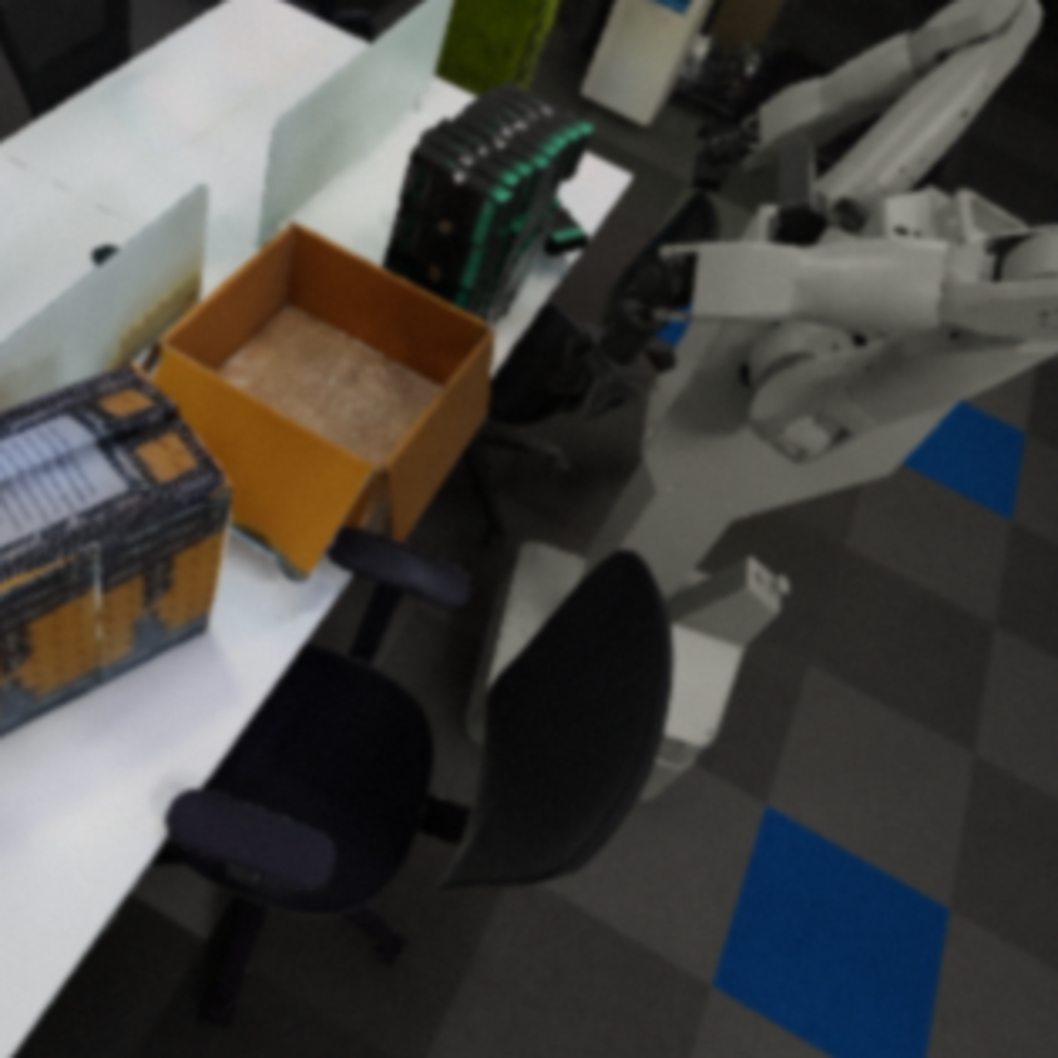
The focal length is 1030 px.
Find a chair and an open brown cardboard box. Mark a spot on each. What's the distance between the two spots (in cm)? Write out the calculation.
Chair: at (569, 780), depth ≈ 149.2 cm
Open brown cardboard box: at (330, 287), depth ≈ 208.4 cm
Gap in the image plane ≈ 95.5 cm
Depth gap = 208.4 - 149.2 = 59.2 cm
Total distance = √(gap in the image plane² + depth gap²) = √(95.5² + 59.2²) = 112.4 cm
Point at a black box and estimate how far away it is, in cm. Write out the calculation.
Location: (434, 253)
Edge pixels: (396, 224), (479, 271)
Apparent size = √((479 - 396)² + (271 - 224)²) = 95 px
Actual size ≈ 18.6 cm
Distance from the camera = focal length · actual size / apparent size = 1030 · 18.6 / 95 = 201.7 cm
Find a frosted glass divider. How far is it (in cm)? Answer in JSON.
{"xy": [300, 156], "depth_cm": 220.8}
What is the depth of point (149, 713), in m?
1.60
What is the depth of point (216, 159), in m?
2.42
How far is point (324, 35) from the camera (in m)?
2.83
